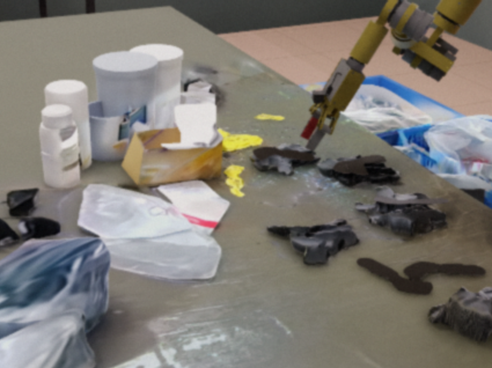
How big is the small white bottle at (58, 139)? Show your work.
True size ≈ 18.7 cm
Endpoints: (56, 104), (62, 188)
Apparent size = √((62 − 56)² + (188 − 104)²) = 84 px
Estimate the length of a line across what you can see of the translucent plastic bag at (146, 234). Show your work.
True size ≈ 29.7 cm
Endpoints: (78, 219), (221, 251)
Apparent size = √((221 − 78)² + (251 − 219)²) = 147 px
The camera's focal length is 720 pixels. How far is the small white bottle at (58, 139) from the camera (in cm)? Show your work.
Distance from the camera = focal length × true size ÷ apparent size = 720 × 18.7 ÷ 84 = 160.3 cm
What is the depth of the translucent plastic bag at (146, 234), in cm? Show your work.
Distance from the camera = focal length × true size ÷ apparent size = 720 × 29.7 ÷ 147 = 145.5 cm
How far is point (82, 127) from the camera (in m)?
1.658
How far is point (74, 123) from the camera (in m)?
1.591
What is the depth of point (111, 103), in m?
1.764
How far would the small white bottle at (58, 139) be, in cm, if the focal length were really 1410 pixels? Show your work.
Distance from the camera = focal length × true size ÷ apparent size = 1410 × 18.7 ÷ 84 = 313.9 cm
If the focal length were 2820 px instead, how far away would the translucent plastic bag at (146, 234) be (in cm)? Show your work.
Distance from the camera = focal length × true size ÷ apparent size = 2820 × 29.7 ÷ 147 = 569.8 cm
